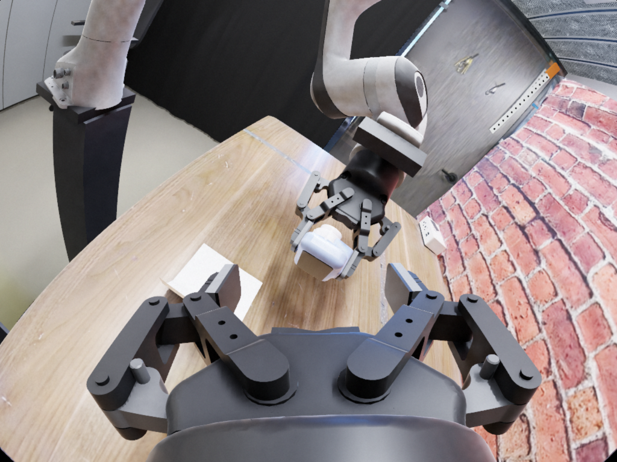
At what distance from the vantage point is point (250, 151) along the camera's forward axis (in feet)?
1.975

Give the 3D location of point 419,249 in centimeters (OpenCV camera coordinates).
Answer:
(34.8, 5.9, 78.1)

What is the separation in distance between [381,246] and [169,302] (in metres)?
0.264

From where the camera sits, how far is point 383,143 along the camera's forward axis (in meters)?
0.295

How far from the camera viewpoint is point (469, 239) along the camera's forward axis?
0.753m

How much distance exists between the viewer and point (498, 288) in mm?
542

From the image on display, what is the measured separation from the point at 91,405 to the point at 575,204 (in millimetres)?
917

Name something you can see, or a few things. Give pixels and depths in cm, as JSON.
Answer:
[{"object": "white box", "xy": [430, 239], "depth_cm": 80.9}]

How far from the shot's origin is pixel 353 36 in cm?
147.5

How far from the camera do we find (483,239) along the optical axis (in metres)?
0.689

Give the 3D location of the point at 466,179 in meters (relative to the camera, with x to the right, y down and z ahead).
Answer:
(0.638, -0.208, 0.928)

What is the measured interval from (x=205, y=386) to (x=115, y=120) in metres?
0.622

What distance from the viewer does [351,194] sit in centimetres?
32.5

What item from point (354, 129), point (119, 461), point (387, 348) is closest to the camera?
point (387, 348)

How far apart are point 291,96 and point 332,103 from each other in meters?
1.641

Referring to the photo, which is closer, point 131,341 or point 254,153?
point 131,341

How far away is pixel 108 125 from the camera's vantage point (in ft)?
1.402

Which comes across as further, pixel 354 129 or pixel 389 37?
pixel 354 129
